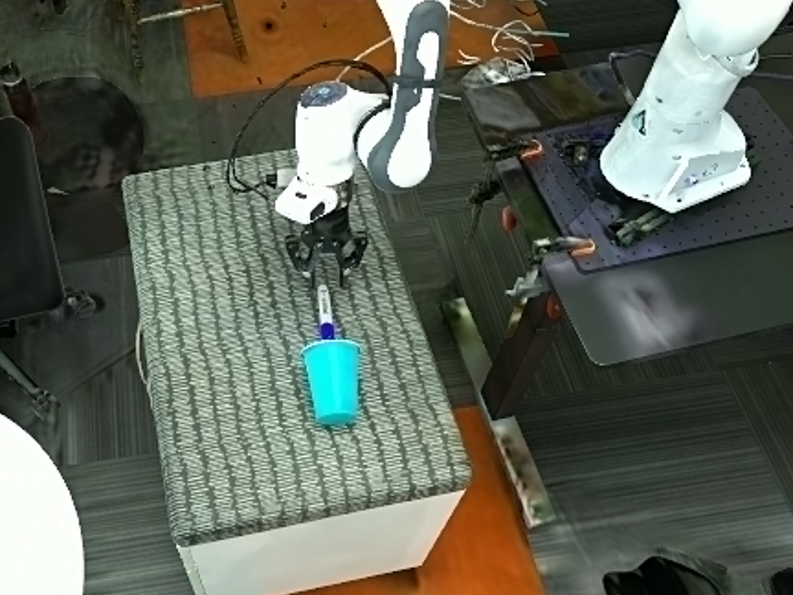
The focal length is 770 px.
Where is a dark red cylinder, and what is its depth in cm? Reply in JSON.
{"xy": [35, 123], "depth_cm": 232.7}
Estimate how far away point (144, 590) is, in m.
1.704
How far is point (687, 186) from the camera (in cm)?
118.0
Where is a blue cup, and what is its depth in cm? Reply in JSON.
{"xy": [325, 362], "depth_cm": 121.7}
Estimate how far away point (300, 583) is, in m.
1.573
